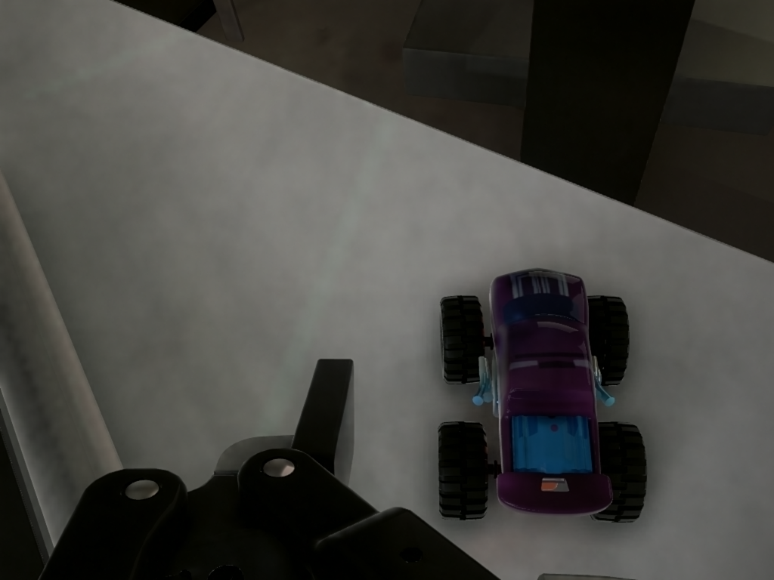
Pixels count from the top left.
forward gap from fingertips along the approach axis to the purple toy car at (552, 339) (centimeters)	2
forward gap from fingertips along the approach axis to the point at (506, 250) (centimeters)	10
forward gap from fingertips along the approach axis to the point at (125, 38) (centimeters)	19
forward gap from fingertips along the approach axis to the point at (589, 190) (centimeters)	12
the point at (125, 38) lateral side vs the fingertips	left
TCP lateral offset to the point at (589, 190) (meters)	right 0.03
